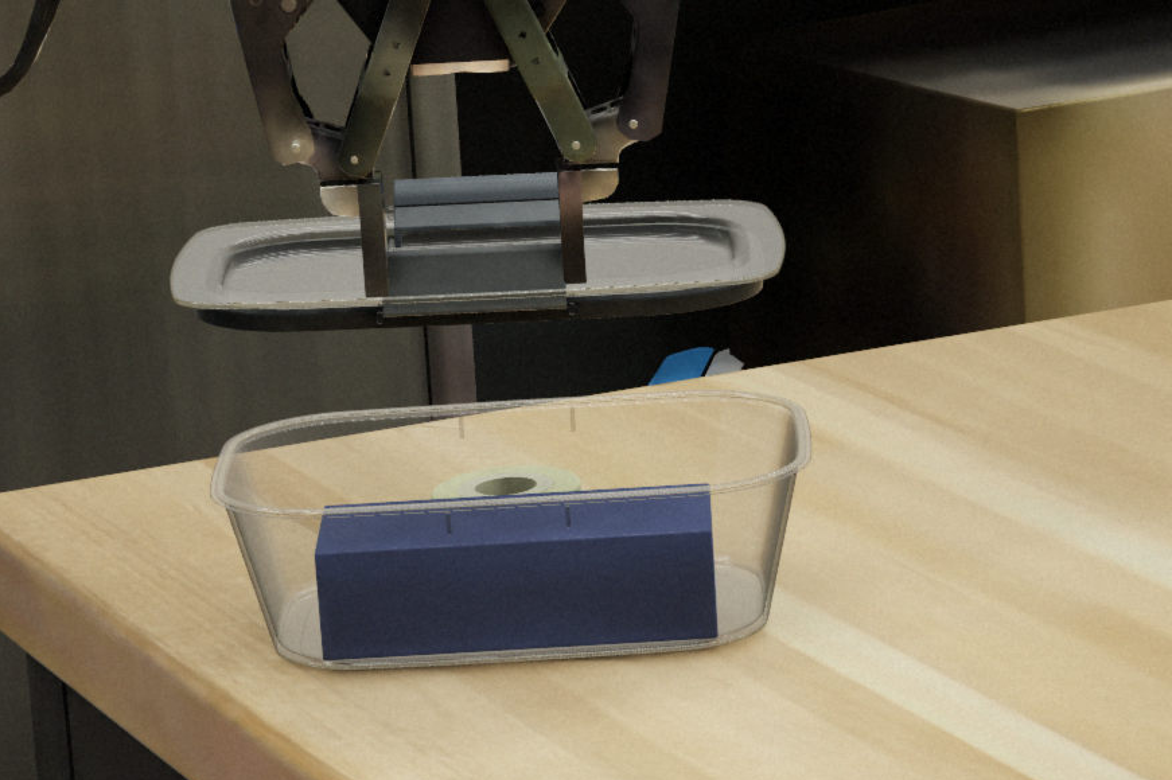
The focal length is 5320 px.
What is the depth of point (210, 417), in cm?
227.4
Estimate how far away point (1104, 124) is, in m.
2.447
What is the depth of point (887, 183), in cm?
252.4
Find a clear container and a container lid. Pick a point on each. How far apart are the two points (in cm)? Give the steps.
Clear container: pixel (300, 569), depth ≈ 170.5 cm
Container lid: pixel (458, 237), depth ≈ 177.5 cm
Difference in the image plane ≈ 12.1 cm
Depth difference = 177.5 − 170.5 = 7.0 cm
Total distance = √(difference in the image plane² + depth difference²) = √(12.1² + 7.0²) = 14.0 cm
